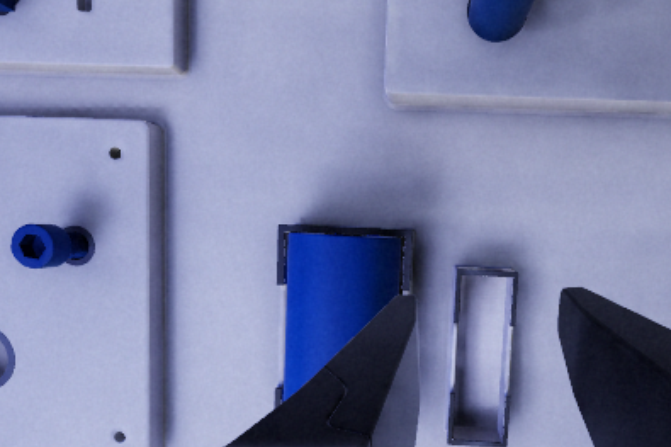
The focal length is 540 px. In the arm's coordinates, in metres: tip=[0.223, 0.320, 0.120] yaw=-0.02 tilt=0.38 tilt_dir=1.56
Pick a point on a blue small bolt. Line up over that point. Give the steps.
Blue small bolt: pixel (28, 252)
Spot straight below the gripper: (464, 285)
Gap right in the picture: about -0.125 m
Gap up in the picture: about 0.017 m
Picture right, in the arm's axes = (cos(yaw), sin(yaw)) = (cos(-0.02), sin(-0.02)) = (1.000, -0.020)
Picture up, in the arm's axes = (-sin(yaw), cos(yaw)) = (0.020, 1.000)
Move = gap right * picture right + gap up * picture up = -0.125 * (1.000, -0.020) + 0.017 * (0.020, 1.000) = (-0.125, 0.019) m
Target = tip + move = (0.223, 0.320) + (-0.125, 0.019) = (0.098, 0.339) m
Length of the move = sqrt((-0.125)^2 + 0.019^2) = 0.126 m
Already lined up (within 0.02 m)? 0.126 >= 0.02, so no
